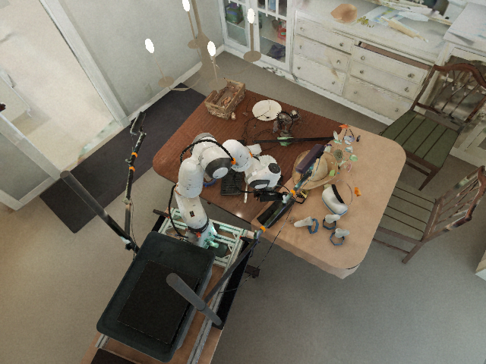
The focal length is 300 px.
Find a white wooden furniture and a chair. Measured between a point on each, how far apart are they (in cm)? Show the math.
White wooden furniture: at (336, 41), depth ≈ 285.9 cm
Chair: at (436, 136), depth ≈ 244.5 cm
Difference in the image plane ≈ 119.0 cm
Depth difference = 285.9 − 244.5 = 41.4 cm
Straight-line distance = √(difference in the image plane² + depth difference²) = √(119.0² + 41.4²) = 126.0 cm
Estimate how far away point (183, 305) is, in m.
1.373
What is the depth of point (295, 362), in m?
2.085
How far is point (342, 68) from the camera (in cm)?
302.1
